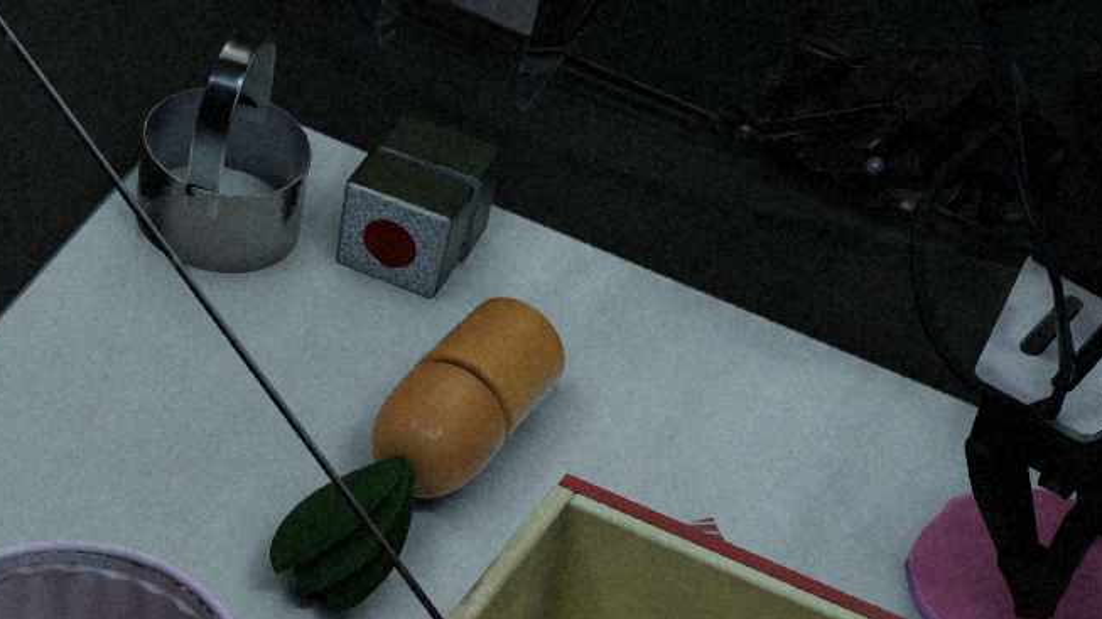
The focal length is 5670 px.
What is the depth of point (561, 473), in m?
1.840
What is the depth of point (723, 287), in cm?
192.5
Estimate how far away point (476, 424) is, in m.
1.804
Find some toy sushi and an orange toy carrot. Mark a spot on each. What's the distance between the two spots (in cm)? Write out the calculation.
Toy sushi: at (397, 247), depth ≈ 188.3 cm
Orange toy carrot: at (439, 449), depth ≈ 179.6 cm
Difference across the image ≈ 7.2 cm
Depth difference = 188.3 - 179.6 = 8.7 cm
Straight-line distance = sqrt(difference across the image^2 + depth difference^2) = sqrt(7.2^2 + 8.7^2) = 11.3 cm
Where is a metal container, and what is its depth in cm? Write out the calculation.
Position in the image: (270, 137)
Opposite edges: (208, 271), (244, 30)
Size in the image = sqrt((244 - 208)^2 + (271 - 30)^2) = 244 px
Real size ≈ 8.2 cm
Distance from the camera = focal length * real size / size in the image = 5670 * 8.2 / 244 = 190.5 cm
